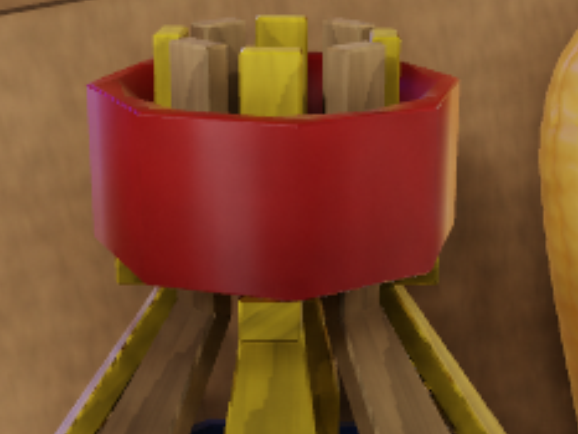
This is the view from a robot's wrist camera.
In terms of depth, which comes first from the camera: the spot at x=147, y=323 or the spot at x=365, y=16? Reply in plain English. the spot at x=147, y=323
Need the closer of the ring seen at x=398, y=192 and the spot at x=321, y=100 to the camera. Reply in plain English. Should be the ring seen at x=398, y=192.
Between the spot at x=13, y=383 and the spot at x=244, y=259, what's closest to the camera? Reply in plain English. The spot at x=244, y=259, I think.
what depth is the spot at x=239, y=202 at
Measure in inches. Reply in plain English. Depth: 3.4 in.
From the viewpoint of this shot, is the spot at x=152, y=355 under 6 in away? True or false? true
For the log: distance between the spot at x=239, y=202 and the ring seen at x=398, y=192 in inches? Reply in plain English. Looks like 0.5 in.
